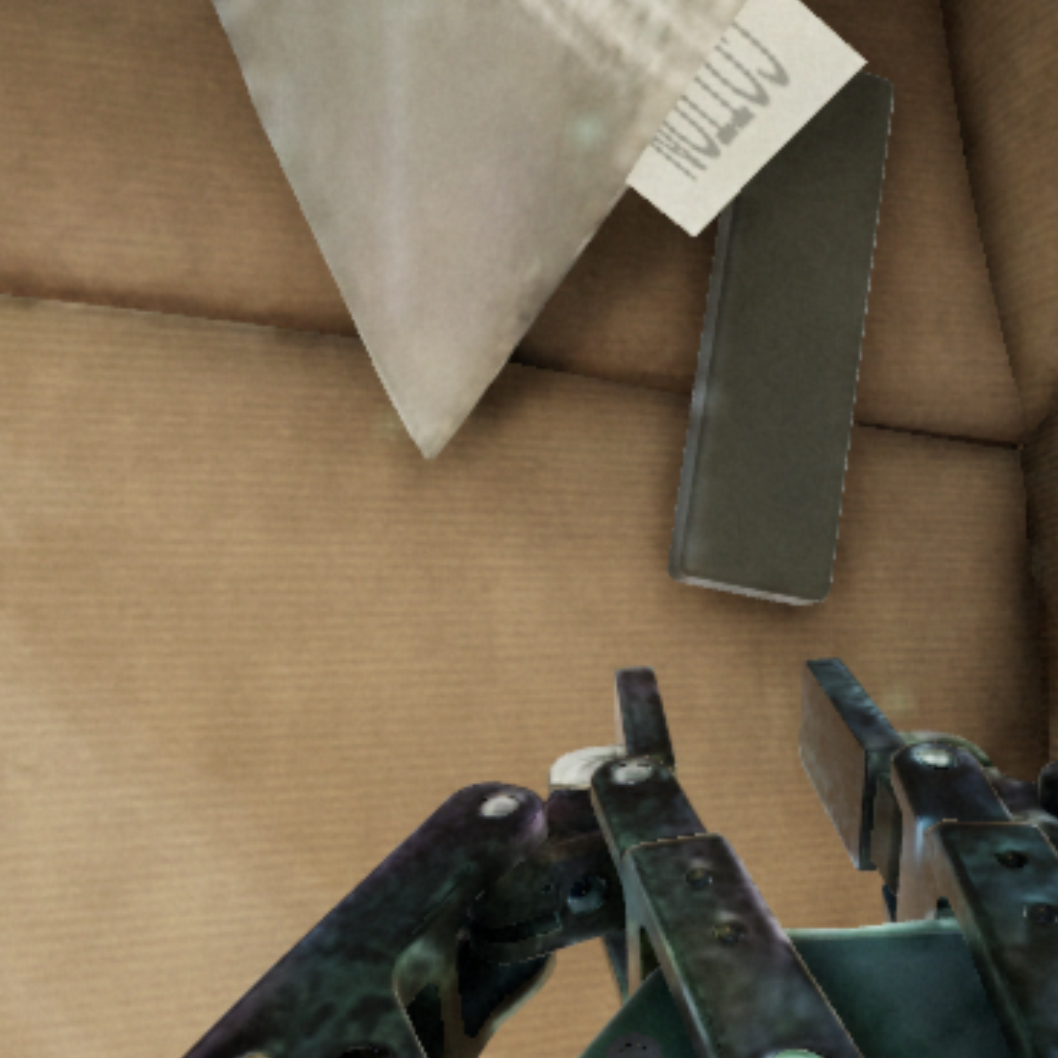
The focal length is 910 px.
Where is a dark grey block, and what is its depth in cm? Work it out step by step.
Pixel: (750, 445)
Edge pixels: (704, 319), (861, 342)
Apparent size = √((861 - 704)² + (342 - 319)²) = 159 px
True size ≈ 4.3 cm
Distance = focal length × true size / apparent size = 910 × 4.3 / 159 = 24.6 cm
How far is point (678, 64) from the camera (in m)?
0.156
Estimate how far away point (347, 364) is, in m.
0.232
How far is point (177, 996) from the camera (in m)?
0.199
